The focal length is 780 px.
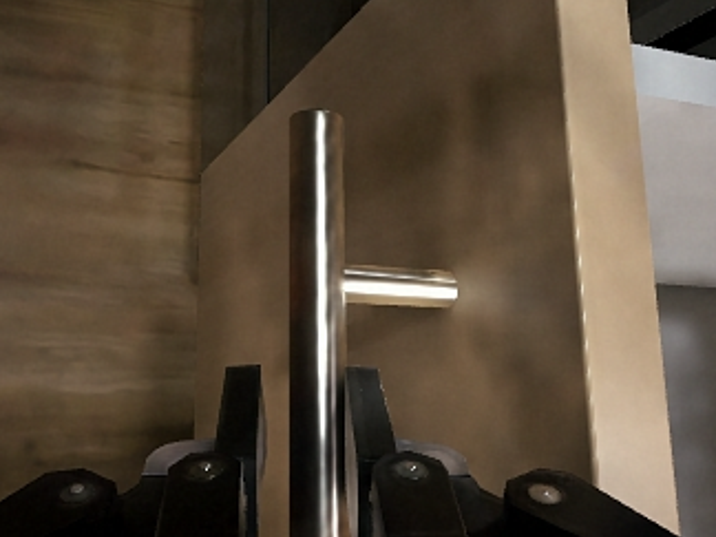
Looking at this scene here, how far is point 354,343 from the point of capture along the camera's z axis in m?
0.224

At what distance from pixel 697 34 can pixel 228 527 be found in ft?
0.793

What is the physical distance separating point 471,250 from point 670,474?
5.7 cm

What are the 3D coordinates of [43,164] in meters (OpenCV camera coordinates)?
(-0.320, -0.105, 0.768)

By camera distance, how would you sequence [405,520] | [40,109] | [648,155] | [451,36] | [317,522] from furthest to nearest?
[40,109], [648,155], [451,36], [317,522], [405,520]

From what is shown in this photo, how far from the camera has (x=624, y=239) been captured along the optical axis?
15.0 centimetres

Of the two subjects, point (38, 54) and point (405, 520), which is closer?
point (405, 520)

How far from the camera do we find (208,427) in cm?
35.4

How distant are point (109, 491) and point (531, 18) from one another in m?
0.118

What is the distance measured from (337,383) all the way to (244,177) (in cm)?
18.6

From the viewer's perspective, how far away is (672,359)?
474 millimetres

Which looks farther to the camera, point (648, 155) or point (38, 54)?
point (38, 54)

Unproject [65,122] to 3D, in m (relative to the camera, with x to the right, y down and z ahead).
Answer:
(-0.304, -0.151, 0.784)

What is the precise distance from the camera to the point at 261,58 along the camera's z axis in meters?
0.621

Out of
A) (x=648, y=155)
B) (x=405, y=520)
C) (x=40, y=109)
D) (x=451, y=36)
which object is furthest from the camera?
(x=40, y=109)

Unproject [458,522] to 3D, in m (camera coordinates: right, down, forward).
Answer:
(0.013, 0.034, 0.109)

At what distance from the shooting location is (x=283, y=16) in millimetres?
575

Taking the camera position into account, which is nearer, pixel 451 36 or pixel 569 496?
pixel 569 496

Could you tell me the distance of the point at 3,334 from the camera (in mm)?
729

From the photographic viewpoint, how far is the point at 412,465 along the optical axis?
0.121 m

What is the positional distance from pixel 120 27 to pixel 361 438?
793mm

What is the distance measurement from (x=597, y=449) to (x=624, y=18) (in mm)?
84

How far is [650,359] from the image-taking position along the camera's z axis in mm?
148
